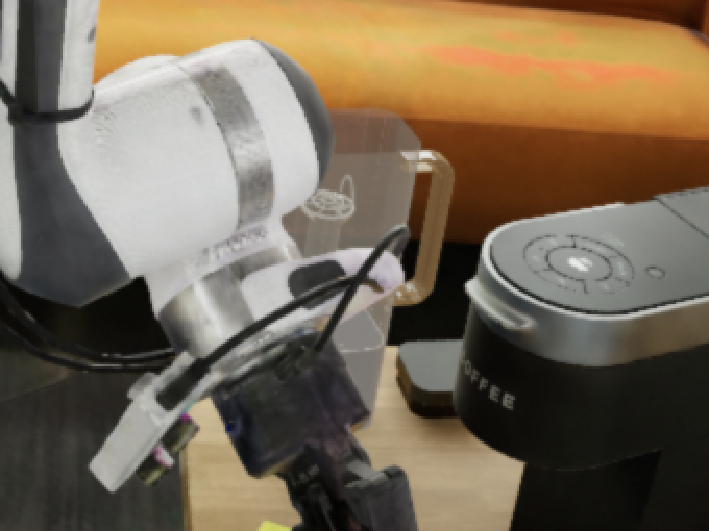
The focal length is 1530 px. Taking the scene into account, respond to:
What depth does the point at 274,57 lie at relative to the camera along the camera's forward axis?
768 mm

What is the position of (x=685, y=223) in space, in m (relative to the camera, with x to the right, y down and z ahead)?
(0.216, -0.027, 0.999)

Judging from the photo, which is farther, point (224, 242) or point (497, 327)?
point (497, 327)

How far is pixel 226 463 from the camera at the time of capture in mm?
1217

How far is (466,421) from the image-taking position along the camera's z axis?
96.0 cm

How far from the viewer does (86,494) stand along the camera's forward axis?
229.3cm

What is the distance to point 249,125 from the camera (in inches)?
29.46

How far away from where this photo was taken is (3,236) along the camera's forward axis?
2.378 feet

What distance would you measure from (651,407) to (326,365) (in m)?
0.233

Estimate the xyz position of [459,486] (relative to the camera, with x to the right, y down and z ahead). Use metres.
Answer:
(0.084, 0.177, 1.231)

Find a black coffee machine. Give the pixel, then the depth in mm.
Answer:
(666, 382), 937 mm

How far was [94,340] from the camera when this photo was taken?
263.9 cm

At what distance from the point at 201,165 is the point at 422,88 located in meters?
1.984

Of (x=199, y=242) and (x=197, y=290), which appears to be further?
(x=197, y=290)

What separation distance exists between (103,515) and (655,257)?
146.5 centimetres

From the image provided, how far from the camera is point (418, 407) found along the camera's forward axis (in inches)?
51.25

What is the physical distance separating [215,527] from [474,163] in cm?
161.7
